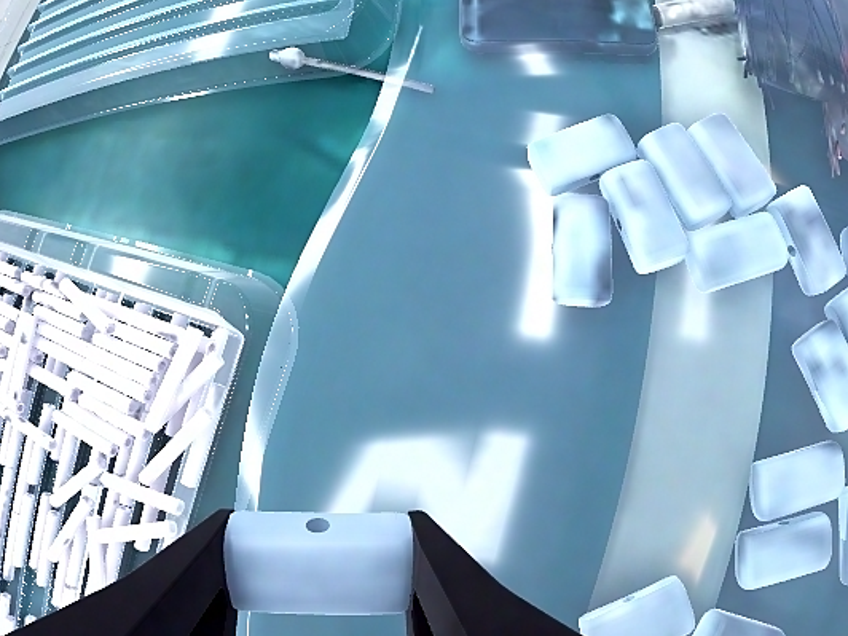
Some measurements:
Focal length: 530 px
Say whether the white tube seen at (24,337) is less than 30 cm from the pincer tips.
Yep

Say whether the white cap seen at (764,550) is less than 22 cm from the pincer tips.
Yep

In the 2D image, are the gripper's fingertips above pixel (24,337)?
Nope

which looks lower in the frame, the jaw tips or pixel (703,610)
Pixel (703,610)

